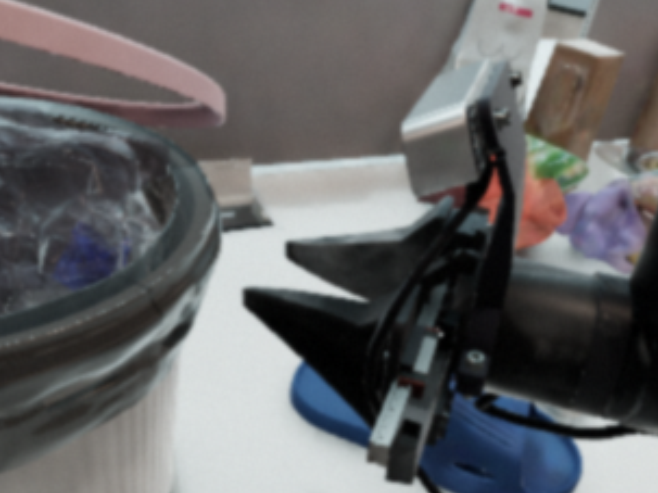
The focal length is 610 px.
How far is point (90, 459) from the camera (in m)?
0.325
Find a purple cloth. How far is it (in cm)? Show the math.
Location: (600, 222)
Edges: (598, 260), (629, 184)
Apparent span = sqrt((629 - 598)**2 + (260 - 184)**2) = 82 px
Physical span ~ 11.8 cm
Distance = focal length * physical span / apparent span = 610 * 11.8 / 82 = 87.8 cm
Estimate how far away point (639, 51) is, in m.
1.172
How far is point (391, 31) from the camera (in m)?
0.877
